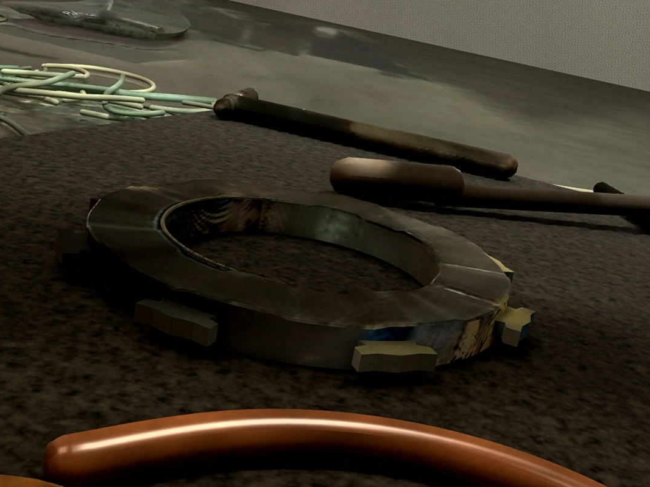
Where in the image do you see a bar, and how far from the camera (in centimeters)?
(242, 107), 44.8 centimeters

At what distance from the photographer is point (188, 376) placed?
0.178m

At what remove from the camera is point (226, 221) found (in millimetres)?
270

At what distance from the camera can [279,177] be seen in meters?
0.353

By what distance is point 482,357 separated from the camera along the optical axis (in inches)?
8.43

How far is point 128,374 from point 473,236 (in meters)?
0.172

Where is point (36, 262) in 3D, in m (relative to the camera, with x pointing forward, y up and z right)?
(0.223, -0.005, -0.071)

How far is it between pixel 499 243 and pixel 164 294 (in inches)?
6.11

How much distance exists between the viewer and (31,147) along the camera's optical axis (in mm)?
330

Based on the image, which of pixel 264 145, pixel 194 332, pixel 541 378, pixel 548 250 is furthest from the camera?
pixel 264 145

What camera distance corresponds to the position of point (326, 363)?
19.1cm

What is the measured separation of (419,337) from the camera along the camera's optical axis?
19.7 cm

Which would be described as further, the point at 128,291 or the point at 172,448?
the point at 128,291

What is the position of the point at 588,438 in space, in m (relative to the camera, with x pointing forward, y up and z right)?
(0.182, -0.040, 0.054)

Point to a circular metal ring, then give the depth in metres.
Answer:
(148,262), 0.205 metres

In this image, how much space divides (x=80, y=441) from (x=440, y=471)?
6.1cm

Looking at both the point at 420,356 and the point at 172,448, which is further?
the point at 420,356

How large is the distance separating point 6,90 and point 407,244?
0.971 meters

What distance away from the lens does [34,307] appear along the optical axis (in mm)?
197
